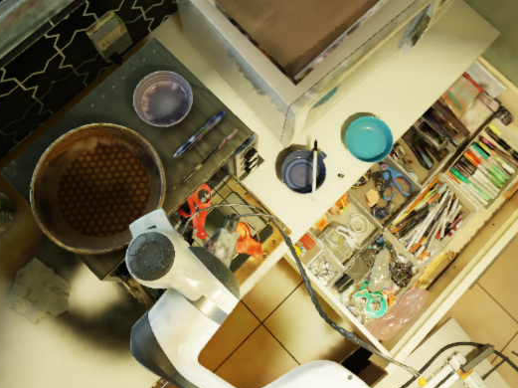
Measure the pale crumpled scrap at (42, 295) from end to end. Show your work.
Actual size ≈ 14.0 cm
Edges: (15, 277), (64, 311)
Size in the image = sqrt((64 - 15)^2 + (311 - 277)^2) = 60 px
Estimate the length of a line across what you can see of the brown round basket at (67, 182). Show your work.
Actual size ≈ 25.0 cm
Edges: (50, 239), (141, 135)
Size in the image = sqrt((141 - 50)^2 + (239 - 135)^2) = 138 px
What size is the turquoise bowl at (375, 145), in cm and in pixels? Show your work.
Actual size ≈ 11.9 cm
Edges: (352, 122), (386, 157)
Size in the image = sqrt((386 - 352)^2 + (157 - 122)^2) = 49 px
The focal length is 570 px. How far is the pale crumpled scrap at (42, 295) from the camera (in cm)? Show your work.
Distance = focal length * actual size / size in the image = 570 * 14.0 / 60 = 133.0 cm
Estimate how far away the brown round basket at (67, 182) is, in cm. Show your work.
Distance = focal length * actual size / size in the image = 570 * 25.0 / 138 = 103.3 cm
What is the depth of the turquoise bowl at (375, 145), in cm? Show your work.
Distance = focal length * actual size / size in the image = 570 * 11.9 / 49 = 138.4 cm
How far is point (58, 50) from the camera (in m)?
1.236
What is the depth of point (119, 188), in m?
1.125
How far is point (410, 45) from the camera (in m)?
1.404
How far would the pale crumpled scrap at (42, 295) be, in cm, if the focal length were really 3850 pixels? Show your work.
Distance = focal length * actual size / size in the image = 3850 * 14.0 / 60 = 898.3 cm
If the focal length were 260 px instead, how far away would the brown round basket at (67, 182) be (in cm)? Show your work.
Distance = focal length * actual size / size in the image = 260 * 25.0 / 138 = 47.1 cm
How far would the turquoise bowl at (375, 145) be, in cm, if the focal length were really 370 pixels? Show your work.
Distance = focal length * actual size / size in the image = 370 * 11.9 / 49 = 89.9 cm
